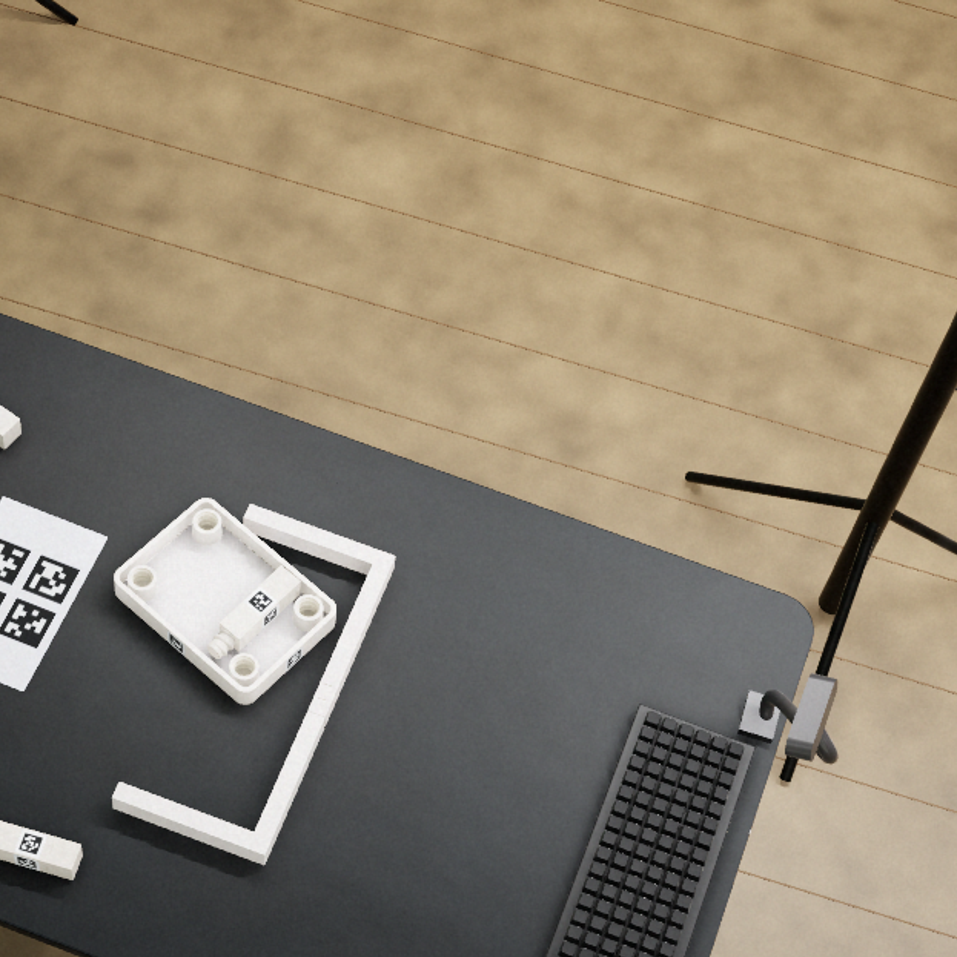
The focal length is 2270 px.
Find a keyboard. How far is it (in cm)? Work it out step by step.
Position in the image: (616, 907)
Edge pixels: (573, 883), (694, 928)
Apparent span = sqrt((694 - 573)^2 + (928 - 883)^2) = 129 px
Physical span ≈ 13.4 cm
Distance = focal length * physical span / apparent span = 2270 * 13.4 / 129 = 235.8 cm
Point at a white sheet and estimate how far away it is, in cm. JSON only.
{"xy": [20, 562], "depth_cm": 252.8}
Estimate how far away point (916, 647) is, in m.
3.412
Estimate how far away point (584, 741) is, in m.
2.477
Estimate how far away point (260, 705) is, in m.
2.467
